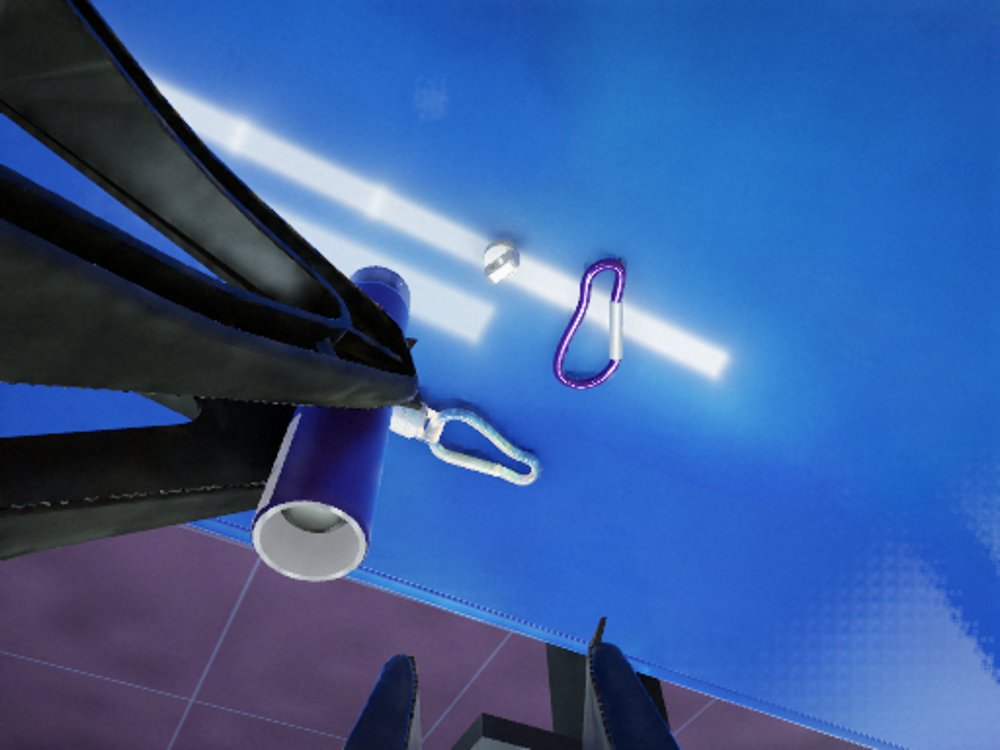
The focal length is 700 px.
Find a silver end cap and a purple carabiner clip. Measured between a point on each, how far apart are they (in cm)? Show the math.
Silver end cap: at (500, 260), depth ≈ 20.6 cm
Purple carabiner clip: at (614, 350), depth ≈ 22.6 cm
Offset across the image ≈ 4.5 cm
Depth offset = 22.6 − 20.6 = 2.0 cm
Distance = √(offset across the image² + depth offset²) = √(4.5² + 2.0²) = 4.9 cm
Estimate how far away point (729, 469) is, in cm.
26.0
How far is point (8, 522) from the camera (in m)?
0.07
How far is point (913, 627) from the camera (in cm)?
31.2
